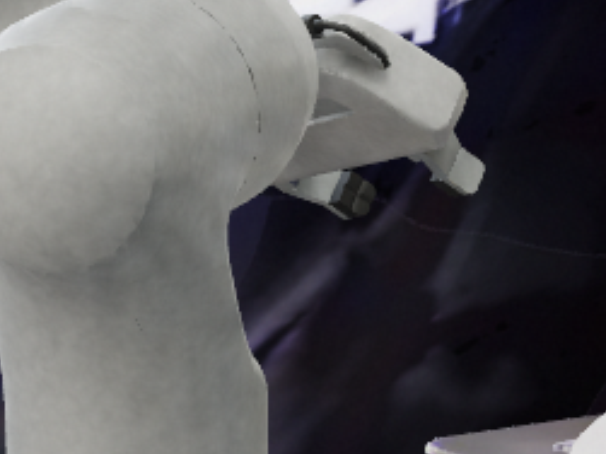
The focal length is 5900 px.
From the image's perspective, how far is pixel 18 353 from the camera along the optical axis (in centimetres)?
243.6

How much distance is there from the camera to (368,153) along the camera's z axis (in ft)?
9.158

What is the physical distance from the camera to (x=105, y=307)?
2391 mm

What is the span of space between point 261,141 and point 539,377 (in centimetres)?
61.3

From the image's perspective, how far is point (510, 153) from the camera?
314.6cm

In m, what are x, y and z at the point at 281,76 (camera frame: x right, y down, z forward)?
(-0.009, -0.063, 2.474)

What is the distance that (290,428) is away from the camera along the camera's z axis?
312.6 centimetres

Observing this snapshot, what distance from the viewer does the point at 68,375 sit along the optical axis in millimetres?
2422

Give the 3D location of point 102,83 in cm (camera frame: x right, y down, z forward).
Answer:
(-7.9, -5.7, 234.2)

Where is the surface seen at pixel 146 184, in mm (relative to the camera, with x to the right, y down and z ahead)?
(-62, -17, 2347)

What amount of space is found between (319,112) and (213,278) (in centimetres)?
37.9

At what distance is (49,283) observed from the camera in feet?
7.807

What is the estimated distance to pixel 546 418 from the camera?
9.921ft

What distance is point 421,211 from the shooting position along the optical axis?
3170 millimetres
